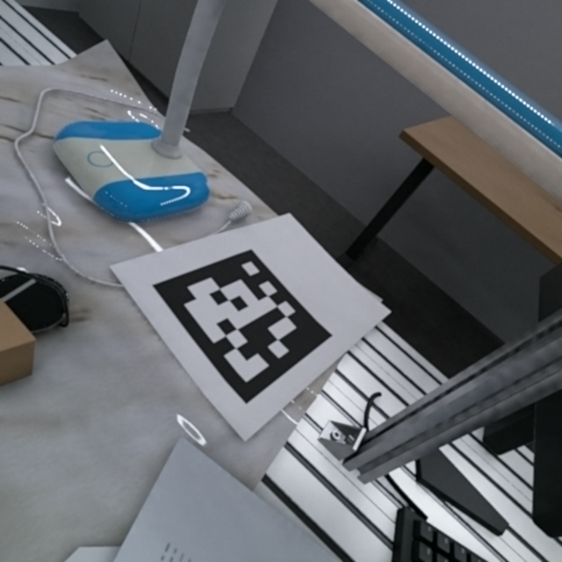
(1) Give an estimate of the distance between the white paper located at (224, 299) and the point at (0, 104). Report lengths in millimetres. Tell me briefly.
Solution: It's about 375 mm.
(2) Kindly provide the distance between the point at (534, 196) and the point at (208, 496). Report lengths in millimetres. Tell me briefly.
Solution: approx 1706 mm
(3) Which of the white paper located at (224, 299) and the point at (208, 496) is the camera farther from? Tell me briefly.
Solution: The white paper located at (224, 299) is further.
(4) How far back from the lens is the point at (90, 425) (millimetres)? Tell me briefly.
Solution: About 303 mm from the camera.
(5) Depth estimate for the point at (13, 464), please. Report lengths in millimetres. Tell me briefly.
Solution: Looks like 266 mm.
